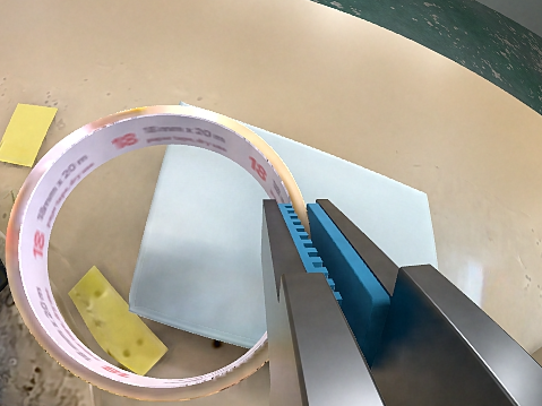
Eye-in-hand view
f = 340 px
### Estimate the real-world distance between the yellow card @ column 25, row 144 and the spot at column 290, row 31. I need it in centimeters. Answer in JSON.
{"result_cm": 24.2}

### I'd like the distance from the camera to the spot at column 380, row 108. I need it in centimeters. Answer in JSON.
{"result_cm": 25.6}

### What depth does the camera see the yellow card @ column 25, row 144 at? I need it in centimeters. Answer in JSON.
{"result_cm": 19.2}

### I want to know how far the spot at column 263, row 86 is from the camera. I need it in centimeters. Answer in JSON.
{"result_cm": 24.5}

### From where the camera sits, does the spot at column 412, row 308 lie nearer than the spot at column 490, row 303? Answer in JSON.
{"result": true}

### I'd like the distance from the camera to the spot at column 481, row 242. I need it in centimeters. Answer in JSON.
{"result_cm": 22.2}

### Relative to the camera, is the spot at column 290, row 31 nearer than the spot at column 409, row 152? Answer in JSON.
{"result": false}

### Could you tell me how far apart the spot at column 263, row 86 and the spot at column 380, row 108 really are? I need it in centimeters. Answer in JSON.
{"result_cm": 9.7}

